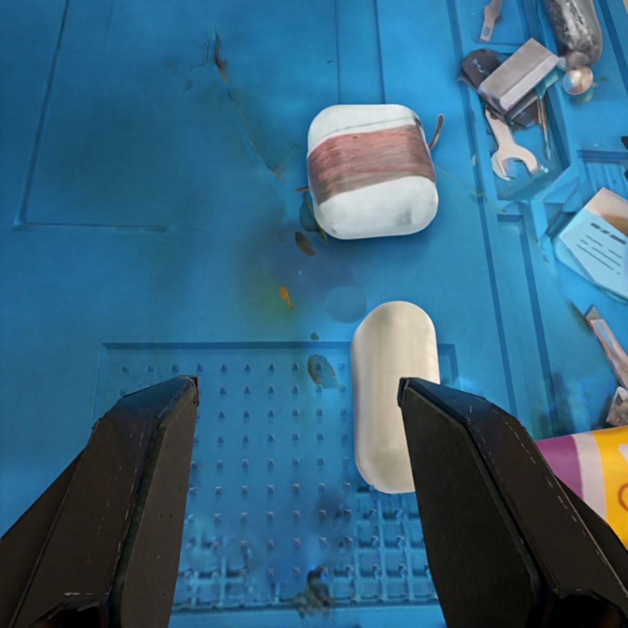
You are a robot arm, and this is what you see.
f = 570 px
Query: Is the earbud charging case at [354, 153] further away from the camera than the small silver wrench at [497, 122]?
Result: no
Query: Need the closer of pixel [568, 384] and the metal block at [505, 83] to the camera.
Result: pixel [568, 384]
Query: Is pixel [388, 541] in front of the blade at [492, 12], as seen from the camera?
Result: yes
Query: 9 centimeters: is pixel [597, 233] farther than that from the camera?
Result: yes
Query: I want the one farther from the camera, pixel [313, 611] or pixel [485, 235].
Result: pixel [485, 235]
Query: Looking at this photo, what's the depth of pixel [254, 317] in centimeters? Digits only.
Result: 19.3
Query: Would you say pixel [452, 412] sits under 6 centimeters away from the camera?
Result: no
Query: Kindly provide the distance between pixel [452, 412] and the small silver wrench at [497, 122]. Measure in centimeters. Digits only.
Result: 19.4
